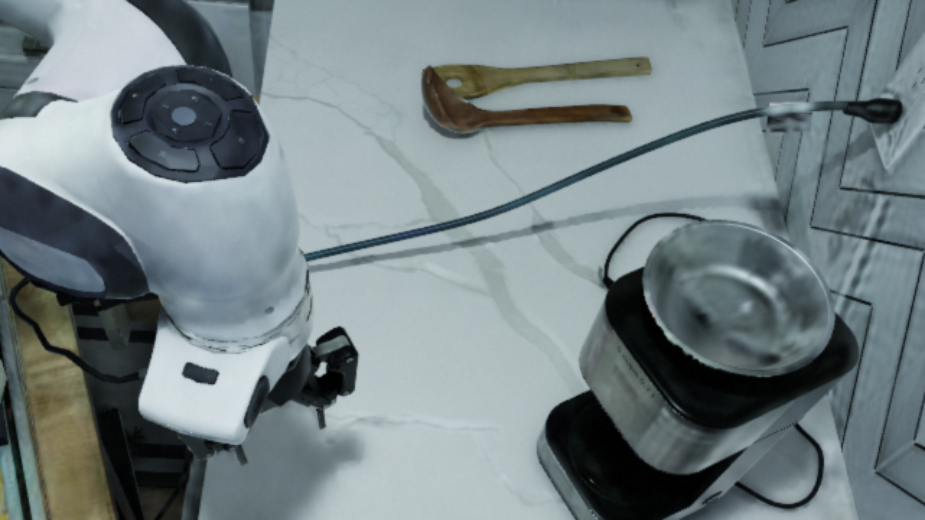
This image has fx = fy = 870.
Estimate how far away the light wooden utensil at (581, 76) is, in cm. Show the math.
Actual span: about 25.6 cm
Edge pixels: (460, 82), (650, 73)
Span in pixels = sqrt((650 - 460)^2 + (82 - 73)^2) = 190 px
Distance = focal length * actual span / span in pixels = 870 * 25.6 / 190 = 117.2 cm
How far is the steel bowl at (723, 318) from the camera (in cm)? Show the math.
Actual span: about 13.5 cm
Edge pixels: (643, 284), (835, 312)
Span in pixels = sqrt((835 - 643)^2 + (312 - 284)^2) = 194 px
Distance = focal length * actual span / span in pixels = 870 * 13.5 / 194 = 60.5 cm
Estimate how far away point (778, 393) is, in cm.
61.4
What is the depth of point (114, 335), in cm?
112.1
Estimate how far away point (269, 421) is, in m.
0.85
